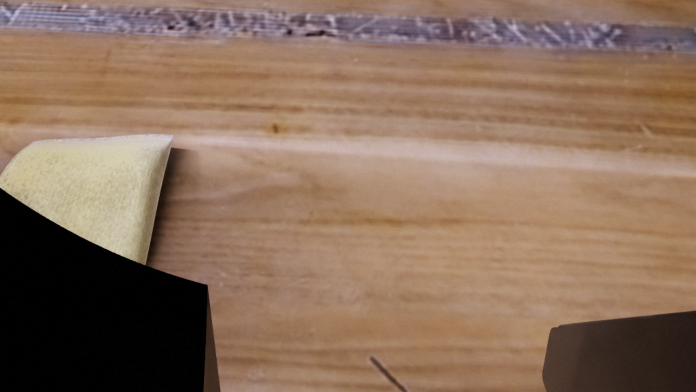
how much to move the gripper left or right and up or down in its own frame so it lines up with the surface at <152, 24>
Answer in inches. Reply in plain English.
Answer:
In the tool frame, pointing the fingers straight at the surface at <152, 24> calls for a shift of 4.3 inches to the left and 1.2 inches down.
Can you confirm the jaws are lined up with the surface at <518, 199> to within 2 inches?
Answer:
Nope.
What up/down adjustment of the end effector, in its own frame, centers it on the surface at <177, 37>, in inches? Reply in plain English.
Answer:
The gripper's vertical error to the surface at <177, 37>, expressed in its own frame, is 1.4 inches down.
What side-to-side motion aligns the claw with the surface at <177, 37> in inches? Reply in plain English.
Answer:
The side-to-side move that centers the gripper on the surface at <177, 37> is 3.7 inches to the left.
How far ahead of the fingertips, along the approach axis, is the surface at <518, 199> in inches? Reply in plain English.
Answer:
The forward offset of the surface at <518, 199> from the gripper's fingertips along the approach axis is 8.1 inches.
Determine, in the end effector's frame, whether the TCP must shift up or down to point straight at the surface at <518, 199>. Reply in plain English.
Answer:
In the tool frame, the vertical direction toward the surface at <518, 199> is down.
